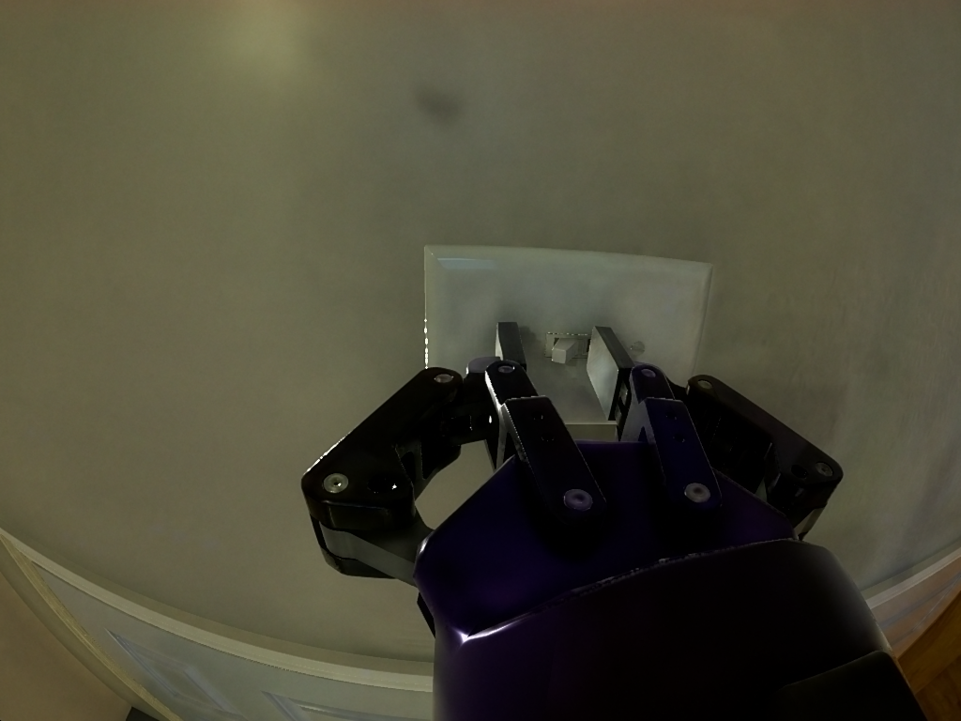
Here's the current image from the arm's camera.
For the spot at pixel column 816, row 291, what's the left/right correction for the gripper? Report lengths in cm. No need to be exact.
right 15

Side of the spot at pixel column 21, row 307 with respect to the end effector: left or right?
left

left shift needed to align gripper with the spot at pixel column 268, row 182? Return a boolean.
True

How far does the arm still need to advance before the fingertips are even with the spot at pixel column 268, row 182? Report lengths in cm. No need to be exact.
2

